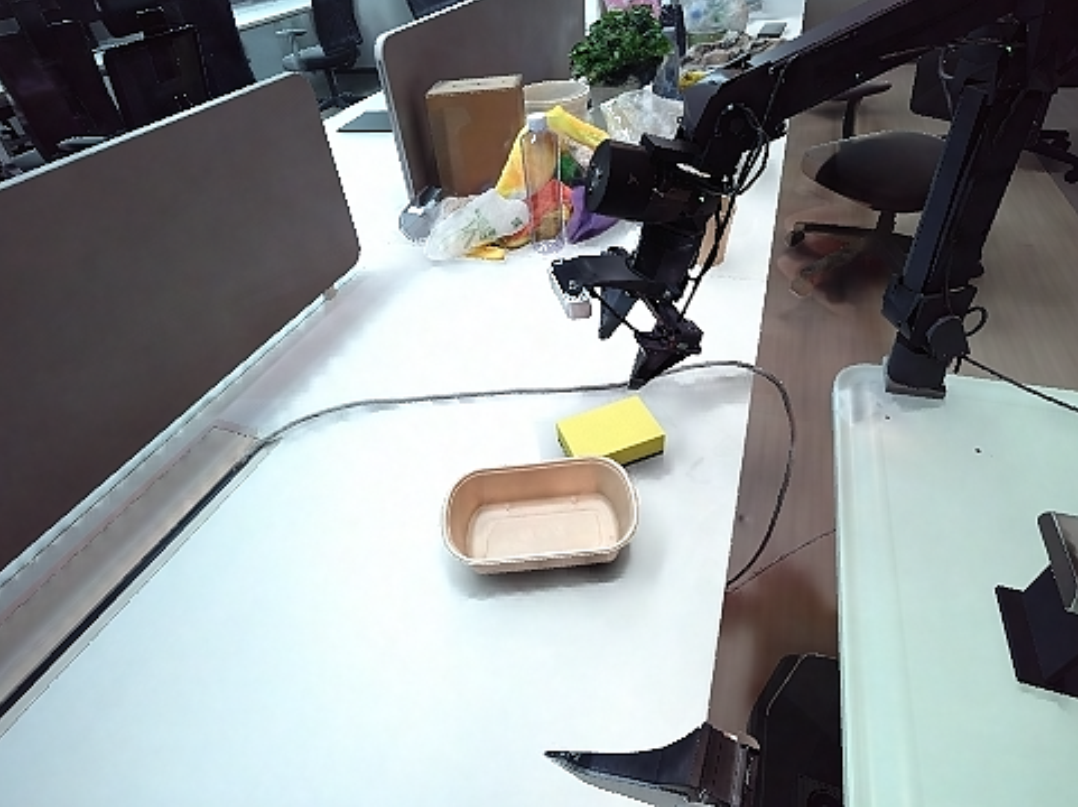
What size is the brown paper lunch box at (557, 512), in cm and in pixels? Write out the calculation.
Real size ≈ 19.3 cm
Endpoints: (439, 524), (640, 504)
Size in the image = √((640 - 439)² + (524 - 504)²) = 202 px
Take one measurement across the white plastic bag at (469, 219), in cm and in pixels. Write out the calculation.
Real size ≈ 17.5 cm
Endpoints: (428, 238), (516, 199)
Size in the image = √((516 - 428)² + (238 - 199)²) = 96 px
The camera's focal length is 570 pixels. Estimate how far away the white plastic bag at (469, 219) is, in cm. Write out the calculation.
Depth = focal length × real size / size in the image = 570 × 17.5 / 96 = 103.9 cm
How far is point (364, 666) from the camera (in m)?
0.50
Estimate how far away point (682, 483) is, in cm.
61.7
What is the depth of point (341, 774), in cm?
43.8
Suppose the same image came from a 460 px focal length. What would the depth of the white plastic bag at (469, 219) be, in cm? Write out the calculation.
Depth = focal length × real size / size in the image = 460 × 17.5 / 96 = 83.9 cm
